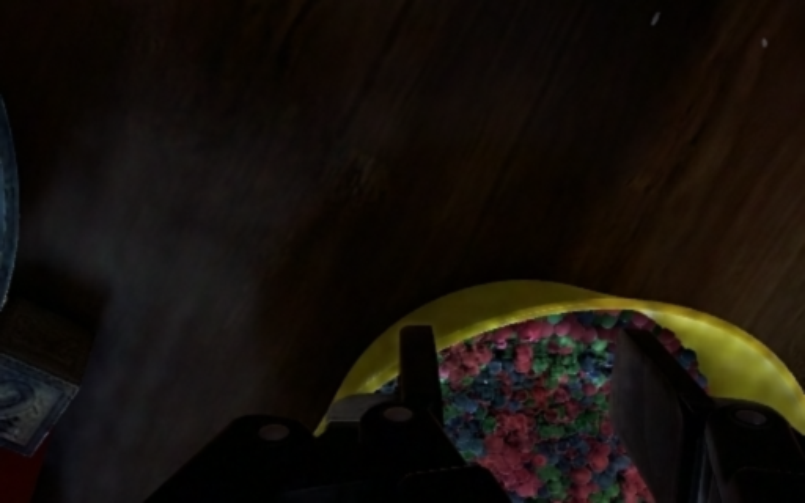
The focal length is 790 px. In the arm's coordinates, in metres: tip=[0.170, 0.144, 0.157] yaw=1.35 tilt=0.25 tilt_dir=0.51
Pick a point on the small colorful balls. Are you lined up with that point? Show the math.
Small colorful balls: at (568, 335)
Going straight down, the gripper lands at: (426, 190)
Gap right in the image: about 0.038 m
Gap up in the image: about -0.034 m
Image right, in the arm's axes = (cos(yaw), sin(yaw)) = (cos(1.35), sin(1.35)) = (0.219, 0.976)
Image up, in the arm's axes = (-sin(yaw), cos(yaw)) = (-0.976, 0.219)
Move = gap right * image right + gap up * image up = 0.038 * (0.219, 0.976) + (-0.034) * (-0.976, 0.219) = (0.042, 0.030) m
Goal = tip + move = (0.170, 0.144) + (0.042, 0.030) = (0.212, 0.174) m
Distance to move = sqrt(0.042^2 + 0.030^2) = 0.052 m
Lined up (within 0.02 m)? 0.052 >= 0.02, so no
